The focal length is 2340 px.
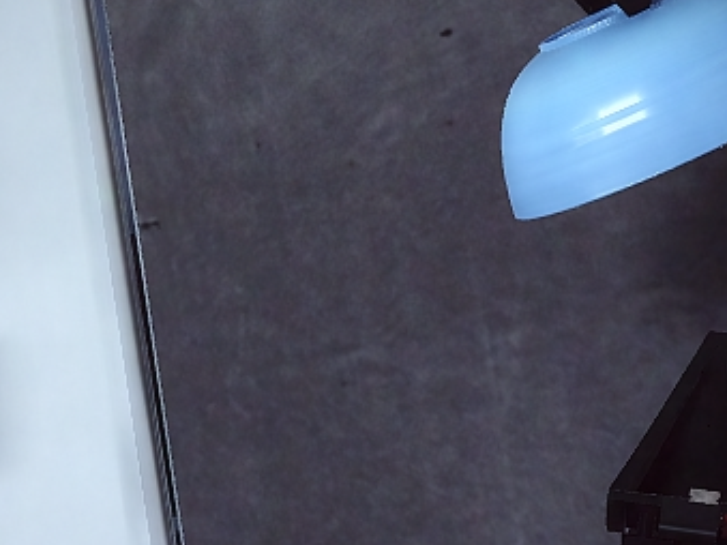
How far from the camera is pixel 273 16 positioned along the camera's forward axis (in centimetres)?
108.0

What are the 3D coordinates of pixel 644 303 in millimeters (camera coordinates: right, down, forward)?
(122, 14, 1017)

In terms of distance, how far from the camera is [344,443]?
3.344 ft

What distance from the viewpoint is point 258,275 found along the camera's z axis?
3.432ft

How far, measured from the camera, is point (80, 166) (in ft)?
3.499

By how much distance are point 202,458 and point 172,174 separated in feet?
0.432

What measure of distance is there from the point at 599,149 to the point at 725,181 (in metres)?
0.187

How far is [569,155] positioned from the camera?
0.863 metres

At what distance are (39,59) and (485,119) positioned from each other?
0.683 ft

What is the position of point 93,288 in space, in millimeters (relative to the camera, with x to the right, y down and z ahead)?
(-120, 7, 1049)

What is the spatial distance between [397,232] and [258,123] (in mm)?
84

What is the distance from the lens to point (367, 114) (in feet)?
3.477

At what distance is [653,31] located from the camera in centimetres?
86.0

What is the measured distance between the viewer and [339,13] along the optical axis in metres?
1.075
